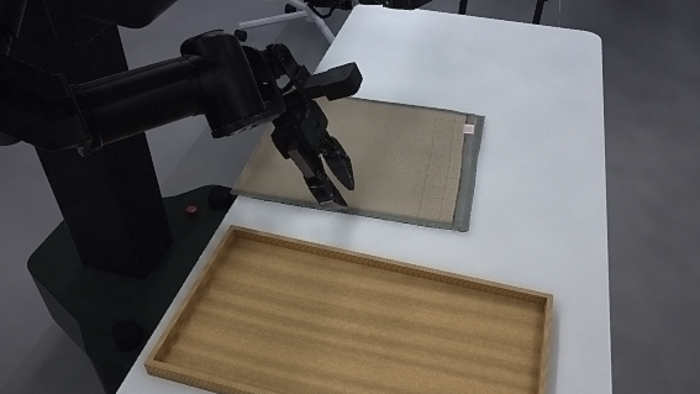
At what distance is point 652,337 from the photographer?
1.826 m

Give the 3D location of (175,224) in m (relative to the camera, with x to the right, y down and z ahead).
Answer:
(-0.461, 0.072, 1.706)

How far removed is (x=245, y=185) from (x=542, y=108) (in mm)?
617

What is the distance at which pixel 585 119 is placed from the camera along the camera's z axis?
1.251m

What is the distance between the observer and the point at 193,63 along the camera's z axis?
2.574 ft

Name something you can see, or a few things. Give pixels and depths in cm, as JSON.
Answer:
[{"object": "wooden tray", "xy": [516, 294], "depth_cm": 90.0}]

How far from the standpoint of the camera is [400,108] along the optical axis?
1.270 metres

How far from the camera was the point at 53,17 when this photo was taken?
1.083 metres

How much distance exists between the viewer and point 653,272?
201.5cm

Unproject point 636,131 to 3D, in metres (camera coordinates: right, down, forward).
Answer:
(1.169, -0.267, 2.588)

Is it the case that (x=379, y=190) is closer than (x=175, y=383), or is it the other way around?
(x=175, y=383)

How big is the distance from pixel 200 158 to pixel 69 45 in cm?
127.2

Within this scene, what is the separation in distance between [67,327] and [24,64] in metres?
1.119

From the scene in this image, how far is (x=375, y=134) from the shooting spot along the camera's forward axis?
120.5 centimetres

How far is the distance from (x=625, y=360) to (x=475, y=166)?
3.209 feet

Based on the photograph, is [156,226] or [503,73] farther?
[156,226]

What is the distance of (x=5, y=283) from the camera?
6.386ft

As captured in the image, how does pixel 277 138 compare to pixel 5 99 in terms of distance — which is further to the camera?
pixel 277 138
